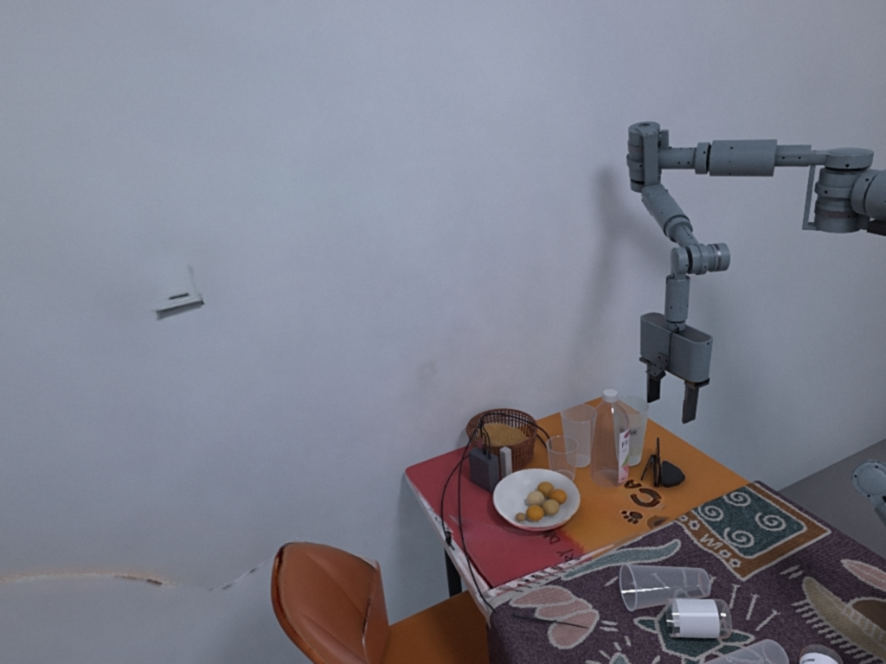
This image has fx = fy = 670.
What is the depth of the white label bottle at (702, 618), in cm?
112.4
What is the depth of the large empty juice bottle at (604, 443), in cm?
142.6
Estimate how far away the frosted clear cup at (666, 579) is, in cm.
117.8
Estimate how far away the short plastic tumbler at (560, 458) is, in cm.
157.5
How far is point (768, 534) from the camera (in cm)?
132.4
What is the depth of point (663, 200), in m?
1.371
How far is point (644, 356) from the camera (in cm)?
135.1
